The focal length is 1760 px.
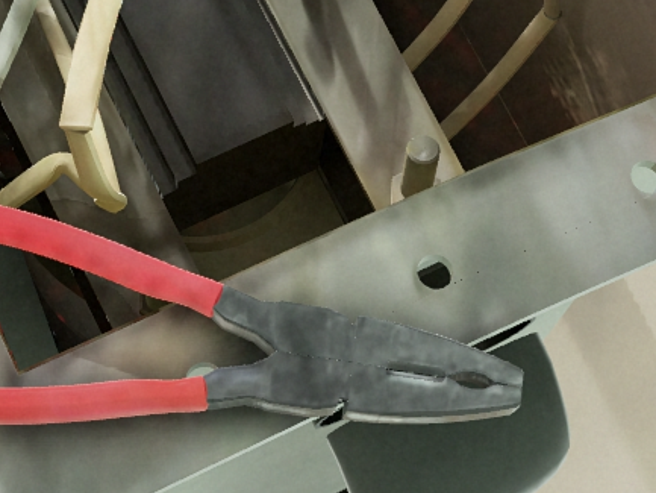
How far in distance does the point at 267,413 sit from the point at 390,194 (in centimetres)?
20.6

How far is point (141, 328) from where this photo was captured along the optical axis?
531 millimetres

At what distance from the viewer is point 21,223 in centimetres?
52.0

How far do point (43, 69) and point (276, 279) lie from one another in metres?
0.215

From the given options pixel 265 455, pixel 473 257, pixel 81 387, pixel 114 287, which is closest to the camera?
pixel 81 387

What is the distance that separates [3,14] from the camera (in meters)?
0.718

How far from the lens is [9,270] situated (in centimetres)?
128.3

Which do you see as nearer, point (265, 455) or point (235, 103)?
point (235, 103)

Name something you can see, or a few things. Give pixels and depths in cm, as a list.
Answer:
- pale yellow insulated sleeves (482, 97): 76.7 cm
- red handled pliers (340, 366): 52.0 cm

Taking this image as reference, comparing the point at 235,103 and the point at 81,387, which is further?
the point at 235,103

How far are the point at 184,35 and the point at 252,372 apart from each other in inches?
9.34

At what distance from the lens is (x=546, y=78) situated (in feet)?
2.532

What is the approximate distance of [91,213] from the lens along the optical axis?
697mm

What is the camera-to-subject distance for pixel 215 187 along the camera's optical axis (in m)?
0.740

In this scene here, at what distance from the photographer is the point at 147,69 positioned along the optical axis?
2.339 feet

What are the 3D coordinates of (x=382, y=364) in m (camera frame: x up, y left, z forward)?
(-0.035, -0.016, 0.521)

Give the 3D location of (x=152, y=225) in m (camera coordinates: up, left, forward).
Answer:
(0.008, 0.070, 0.698)

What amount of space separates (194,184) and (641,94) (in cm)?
18.4
